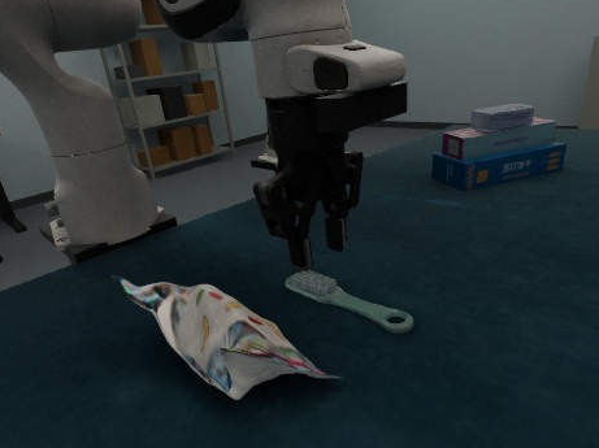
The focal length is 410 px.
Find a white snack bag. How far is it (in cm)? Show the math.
Location: (213, 336)
Endpoints: (197, 372), (241, 303)
Apparent span = √((241 - 197)² + (372 - 303)²) = 82 px
Physical span ≈ 6.4 cm
Depth = focal length · physical span / apparent span = 410 · 6.4 / 82 = 32.0 cm
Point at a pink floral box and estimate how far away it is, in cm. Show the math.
Location: (482, 142)
Endpoints: (441, 148), (556, 127)
Apparent span = √((556 - 441)² + (148 - 127)²) = 117 px
Physical span ≈ 20.3 cm
Depth = focal length · physical span / apparent span = 410 · 20.3 / 117 = 71.1 cm
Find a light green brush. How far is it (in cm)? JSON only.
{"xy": [313, 287], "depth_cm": 44.3}
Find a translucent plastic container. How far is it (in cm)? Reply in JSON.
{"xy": [519, 116], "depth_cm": 69.2}
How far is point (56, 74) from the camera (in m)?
0.544
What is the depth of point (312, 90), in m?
0.319
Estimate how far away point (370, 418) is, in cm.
29.5
